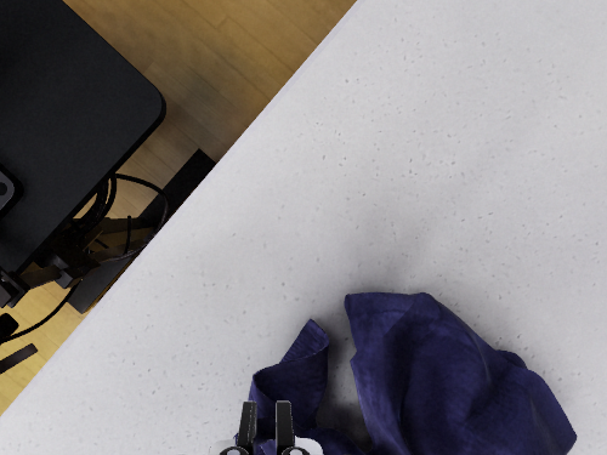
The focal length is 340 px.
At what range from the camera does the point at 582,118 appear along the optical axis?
27.0 centimetres

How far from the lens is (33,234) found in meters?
0.296

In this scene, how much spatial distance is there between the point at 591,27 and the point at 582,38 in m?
0.011

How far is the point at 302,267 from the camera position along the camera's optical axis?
9.90 inches

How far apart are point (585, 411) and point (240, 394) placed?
25.4 cm

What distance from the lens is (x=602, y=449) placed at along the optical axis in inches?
11.20

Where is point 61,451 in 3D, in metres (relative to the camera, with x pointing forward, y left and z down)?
(0.238, 0.176, 0.162)

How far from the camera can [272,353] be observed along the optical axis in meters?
0.252

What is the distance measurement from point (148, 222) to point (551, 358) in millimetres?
954

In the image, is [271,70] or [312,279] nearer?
[312,279]

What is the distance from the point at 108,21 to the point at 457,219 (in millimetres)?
1239

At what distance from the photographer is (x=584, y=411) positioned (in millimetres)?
282

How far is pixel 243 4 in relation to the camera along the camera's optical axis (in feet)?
3.487

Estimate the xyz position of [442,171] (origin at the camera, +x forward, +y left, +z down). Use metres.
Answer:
(0.260, -0.099, -0.041)

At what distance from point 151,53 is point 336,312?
1.121m

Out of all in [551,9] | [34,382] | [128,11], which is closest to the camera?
[34,382]

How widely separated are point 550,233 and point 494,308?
2.70 inches

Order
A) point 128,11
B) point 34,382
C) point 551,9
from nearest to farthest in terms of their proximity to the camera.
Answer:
point 34,382, point 551,9, point 128,11

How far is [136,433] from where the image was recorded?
243 millimetres

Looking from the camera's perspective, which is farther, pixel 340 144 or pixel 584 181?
pixel 584 181

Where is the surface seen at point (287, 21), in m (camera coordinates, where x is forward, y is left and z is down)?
(1.082, 0.059, -0.666)

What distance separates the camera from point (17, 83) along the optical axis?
28.8cm
